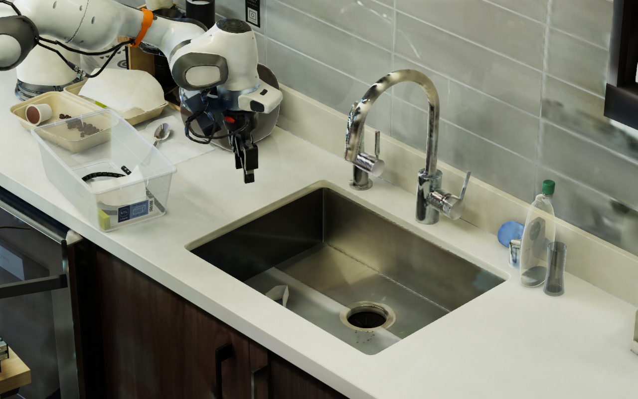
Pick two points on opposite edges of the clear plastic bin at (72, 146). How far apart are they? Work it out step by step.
True size ≈ 21.5 cm
Edges: (68, 200), (138, 131)
Size in the image = sqrt((138 - 68)^2 + (200 - 131)^2) = 98 px
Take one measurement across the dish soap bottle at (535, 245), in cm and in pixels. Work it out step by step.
True size ≈ 22.6 cm
Edges: (526, 286), (551, 180)
Size in the image = sqrt((551 - 526)^2 + (286 - 180)^2) = 109 px
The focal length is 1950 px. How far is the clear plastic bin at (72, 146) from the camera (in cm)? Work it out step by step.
Distance = focal length * true size / size in the image = 1950 * 21.5 / 98 = 427.8 cm
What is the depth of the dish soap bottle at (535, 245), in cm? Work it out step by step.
Distance = focal length * true size / size in the image = 1950 * 22.6 / 109 = 404.3 cm
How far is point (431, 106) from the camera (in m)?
3.992
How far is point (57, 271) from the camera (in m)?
4.202
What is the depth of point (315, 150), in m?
4.400
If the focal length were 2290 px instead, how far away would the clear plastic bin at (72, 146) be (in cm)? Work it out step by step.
Distance = focal length * true size / size in the image = 2290 * 21.5 / 98 = 502.4 cm
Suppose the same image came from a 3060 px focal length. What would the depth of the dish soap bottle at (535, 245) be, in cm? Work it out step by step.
Distance = focal length * true size / size in the image = 3060 * 22.6 / 109 = 634.5 cm
